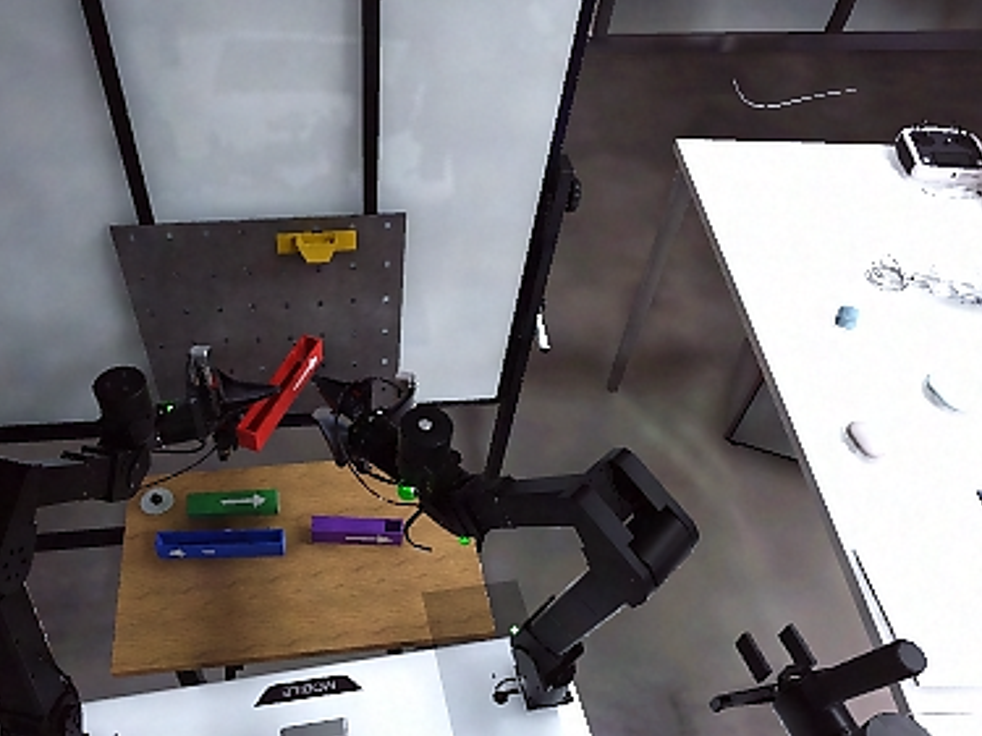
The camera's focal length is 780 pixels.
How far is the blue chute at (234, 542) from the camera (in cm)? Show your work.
Physical size ≈ 20.1 cm
Edges: (155, 542), (285, 542)
Size in the image = 285 - 155 = 130 px
Distance from the camera = focal length × physical size / size in the image = 780 × 20.1 / 130 = 120.6 cm
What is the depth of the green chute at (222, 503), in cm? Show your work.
Physical size ≈ 14.0 cm
Edges: (186, 506), (277, 501)
Size in the image = √((277 - 186)² + (506 - 501)²) = 91 px
Distance from the camera = focal length × physical size / size in the image = 780 × 14.0 / 91 = 120.0 cm
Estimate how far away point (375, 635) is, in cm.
111.0
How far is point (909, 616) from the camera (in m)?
1.067
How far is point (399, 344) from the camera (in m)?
1.258
